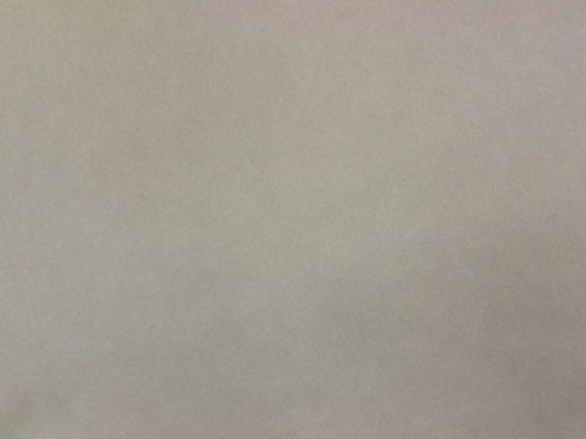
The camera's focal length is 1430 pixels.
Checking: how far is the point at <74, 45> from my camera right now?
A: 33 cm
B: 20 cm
A

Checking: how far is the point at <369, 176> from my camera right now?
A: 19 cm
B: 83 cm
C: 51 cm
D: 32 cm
D

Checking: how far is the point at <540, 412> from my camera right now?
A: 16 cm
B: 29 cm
B

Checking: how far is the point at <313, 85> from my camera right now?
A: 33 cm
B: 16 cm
A

